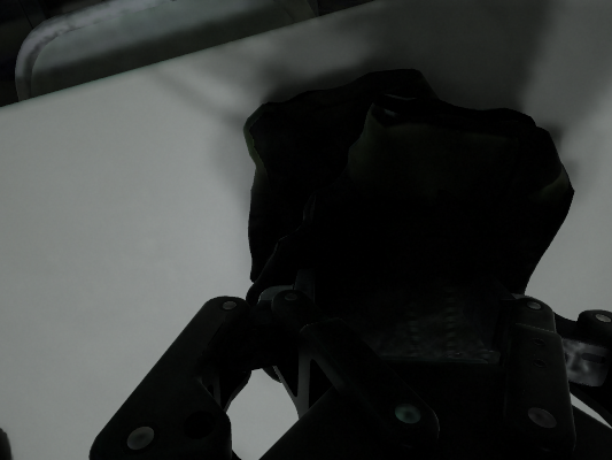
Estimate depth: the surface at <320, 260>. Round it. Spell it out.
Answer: six inches
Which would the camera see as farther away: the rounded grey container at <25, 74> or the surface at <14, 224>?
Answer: the rounded grey container at <25, 74>
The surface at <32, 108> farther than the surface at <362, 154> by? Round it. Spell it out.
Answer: two inches
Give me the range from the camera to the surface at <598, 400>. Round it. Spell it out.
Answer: four inches
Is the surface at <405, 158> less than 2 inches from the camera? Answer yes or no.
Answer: no
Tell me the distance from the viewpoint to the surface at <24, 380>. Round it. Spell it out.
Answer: nine inches
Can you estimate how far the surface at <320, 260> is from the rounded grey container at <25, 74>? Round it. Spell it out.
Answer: eighteen inches
